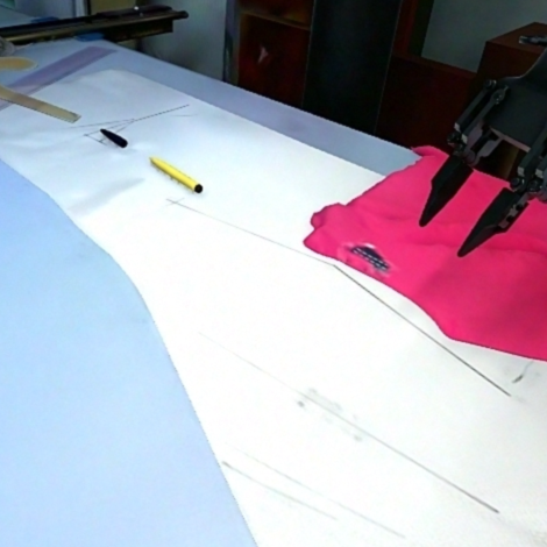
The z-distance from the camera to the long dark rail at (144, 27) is 124.1cm.
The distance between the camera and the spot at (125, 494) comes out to 32.6cm.
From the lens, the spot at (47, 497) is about 32.0cm away.
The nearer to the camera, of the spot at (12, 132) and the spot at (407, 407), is the spot at (407, 407).
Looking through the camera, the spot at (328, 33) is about 81.7cm away.
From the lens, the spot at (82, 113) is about 77.4cm away.
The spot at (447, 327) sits 46.7cm from the camera.
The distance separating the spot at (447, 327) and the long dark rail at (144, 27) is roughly 106.9cm.
